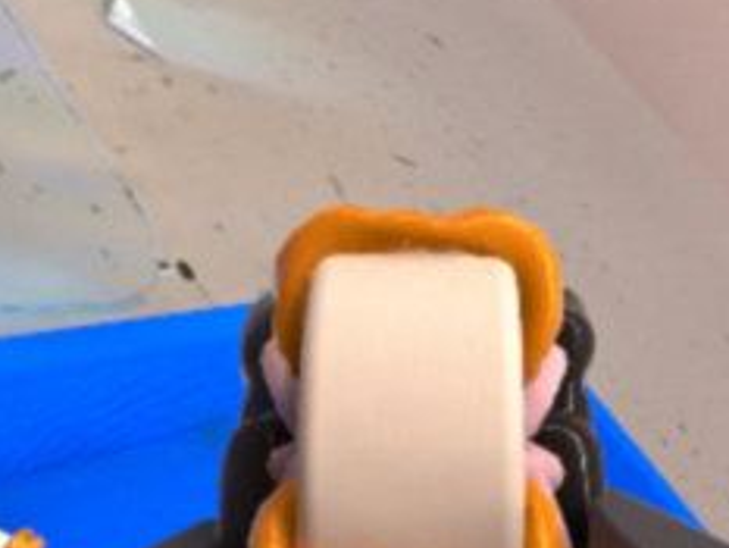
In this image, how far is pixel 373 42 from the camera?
2.114ft

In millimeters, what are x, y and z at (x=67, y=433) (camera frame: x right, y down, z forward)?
(-64, 34, 296)

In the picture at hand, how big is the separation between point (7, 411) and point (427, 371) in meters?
0.216

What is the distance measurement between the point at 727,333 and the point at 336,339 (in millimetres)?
634

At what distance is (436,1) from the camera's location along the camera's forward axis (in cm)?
76.1

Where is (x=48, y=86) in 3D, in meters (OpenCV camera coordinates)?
(-0.098, -0.058, 0.423)

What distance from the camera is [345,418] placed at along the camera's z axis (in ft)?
0.244

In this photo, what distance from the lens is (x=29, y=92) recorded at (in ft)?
1.355

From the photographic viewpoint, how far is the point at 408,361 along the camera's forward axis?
0.075 m

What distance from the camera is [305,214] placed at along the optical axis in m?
0.473

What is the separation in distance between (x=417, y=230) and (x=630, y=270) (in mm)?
583

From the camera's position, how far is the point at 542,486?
83mm

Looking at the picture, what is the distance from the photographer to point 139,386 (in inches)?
12.18

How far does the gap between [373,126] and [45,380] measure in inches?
12.16

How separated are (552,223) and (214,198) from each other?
0.762ft

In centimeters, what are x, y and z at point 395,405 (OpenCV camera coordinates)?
(0.2, 0.7, 7.4)

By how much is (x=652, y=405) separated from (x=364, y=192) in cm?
15.1

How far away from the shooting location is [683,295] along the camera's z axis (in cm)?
67.8
